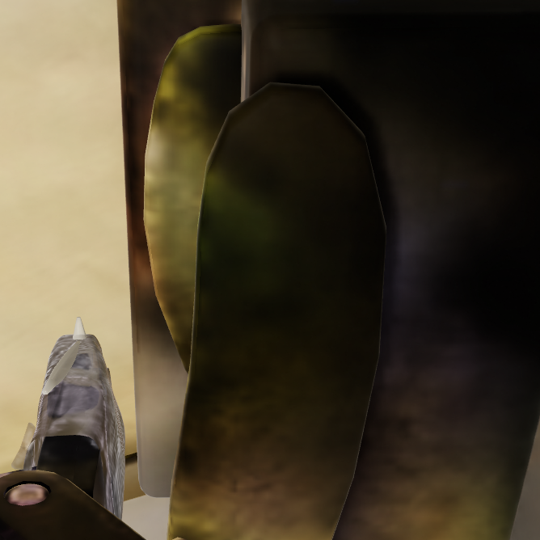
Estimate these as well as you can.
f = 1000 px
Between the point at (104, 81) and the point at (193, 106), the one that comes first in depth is the point at (193, 106).
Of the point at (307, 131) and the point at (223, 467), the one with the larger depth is the point at (223, 467).
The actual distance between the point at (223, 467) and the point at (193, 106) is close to 5.8 cm.
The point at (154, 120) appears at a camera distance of 16.1 cm.
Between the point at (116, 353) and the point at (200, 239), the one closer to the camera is the point at (200, 239).
